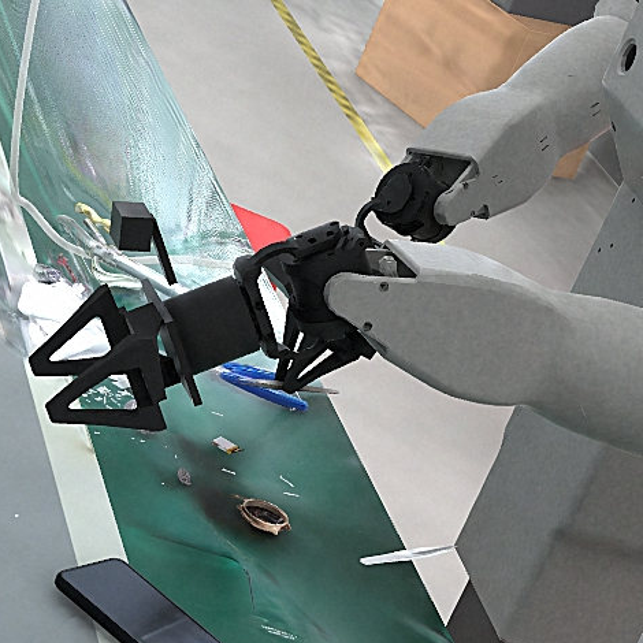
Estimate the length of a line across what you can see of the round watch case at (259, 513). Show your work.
True span ≈ 4.9 cm
Edges: (242, 504), (291, 529)
Apparent span = √((291 - 242)² + (529 - 504)²) = 55 px
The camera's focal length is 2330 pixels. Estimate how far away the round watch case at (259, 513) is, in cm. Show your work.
Depth = focal length · true span / apparent span = 2330 · 4.9 / 55 = 207.6 cm
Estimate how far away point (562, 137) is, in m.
2.274
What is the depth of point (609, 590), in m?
2.059
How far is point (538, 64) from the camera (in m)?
2.292
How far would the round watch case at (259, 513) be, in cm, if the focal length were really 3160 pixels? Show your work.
Depth = focal length · true span / apparent span = 3160 · 4.9 / 55 = 281.5 cm
